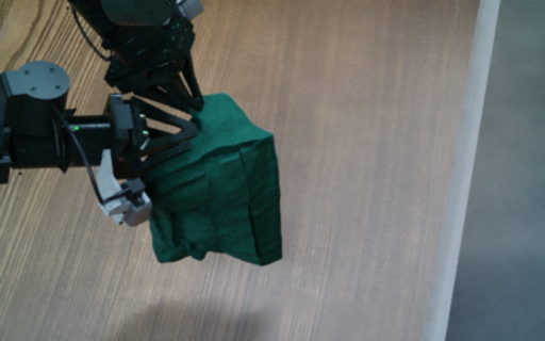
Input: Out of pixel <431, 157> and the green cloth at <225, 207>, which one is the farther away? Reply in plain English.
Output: Pixel <431, 157> is deeper.
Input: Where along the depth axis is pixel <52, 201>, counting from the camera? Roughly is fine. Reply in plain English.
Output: I'd say 2.3 m.
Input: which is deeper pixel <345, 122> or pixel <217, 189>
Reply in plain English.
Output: Pixel <345, 122> is deeper.
